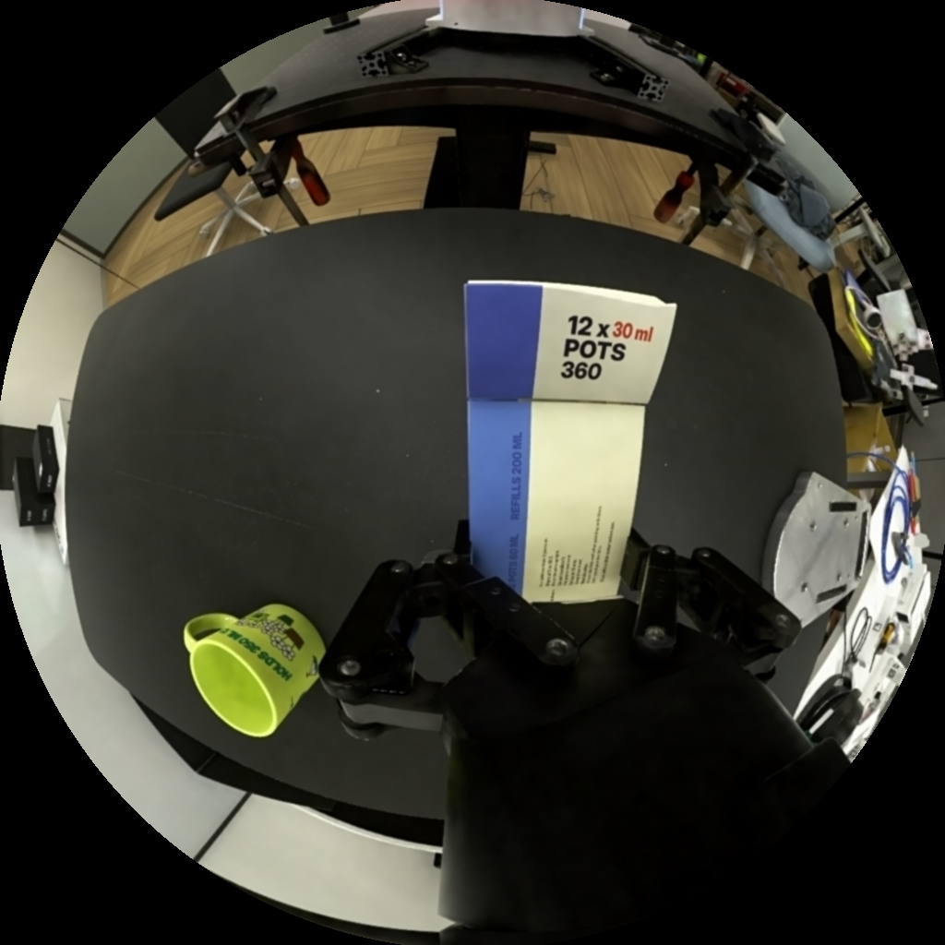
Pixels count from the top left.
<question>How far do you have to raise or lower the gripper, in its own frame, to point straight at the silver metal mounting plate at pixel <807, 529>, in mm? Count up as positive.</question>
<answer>-45</answer>
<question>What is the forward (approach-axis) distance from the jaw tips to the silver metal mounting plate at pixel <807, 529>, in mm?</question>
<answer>49</answer>
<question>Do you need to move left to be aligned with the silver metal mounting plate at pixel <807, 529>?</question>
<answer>No</answer>
